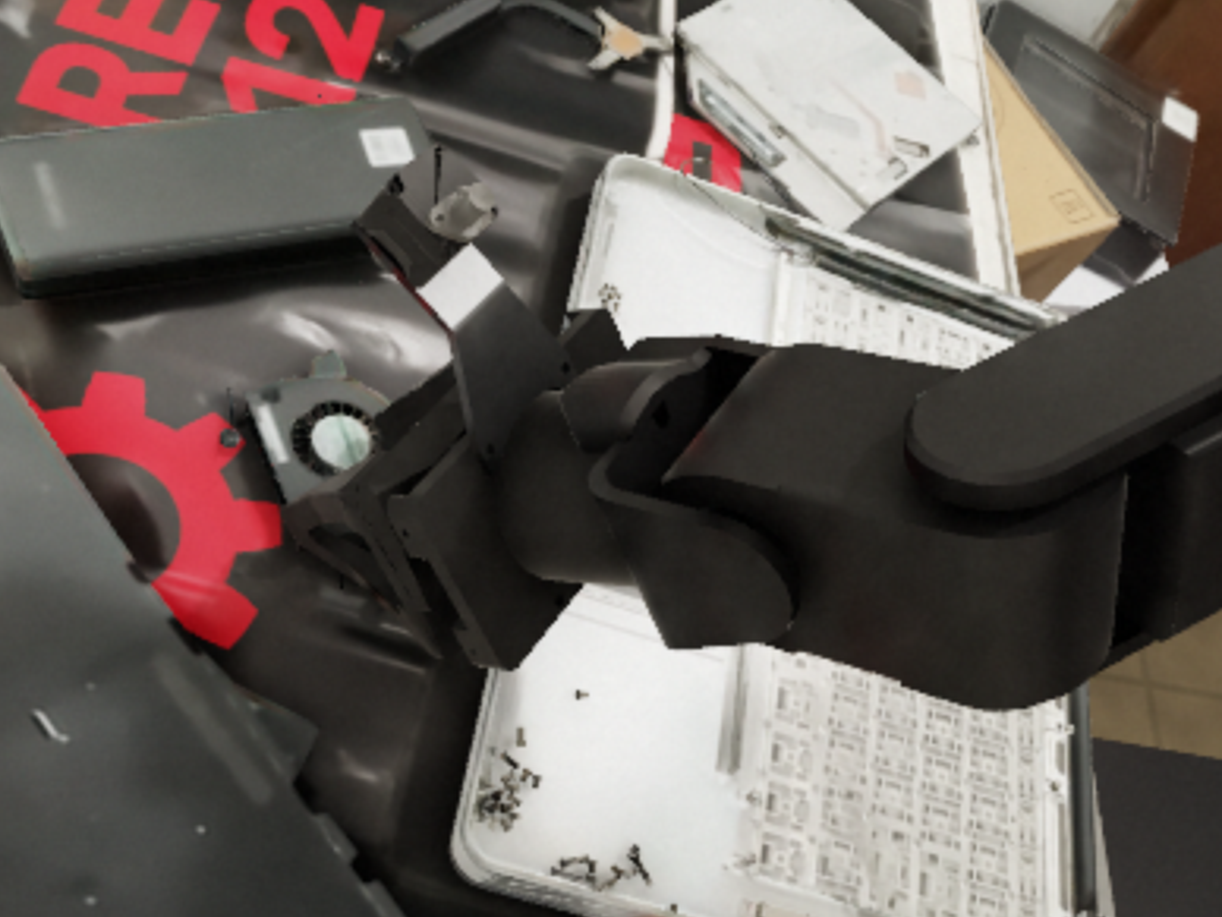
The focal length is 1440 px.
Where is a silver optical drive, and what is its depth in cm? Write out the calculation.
Position in the image: (782, 45)
Edges: (718, 0), (907, 182)
Size in pixels = √((907 - 718)² + (182 - 0)²) = 262 px
Real size ≈ 12.8 cm
Distance = focal length · real size / size in pixels = 1440 · 12.8 / 262 = 70.4 cm
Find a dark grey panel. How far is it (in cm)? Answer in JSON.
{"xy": [190, 893], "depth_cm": 42.1}
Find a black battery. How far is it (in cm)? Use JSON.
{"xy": [42, 193], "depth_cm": 51.6}
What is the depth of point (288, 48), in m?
0.605
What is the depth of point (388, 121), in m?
0.576
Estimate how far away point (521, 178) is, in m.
0.610
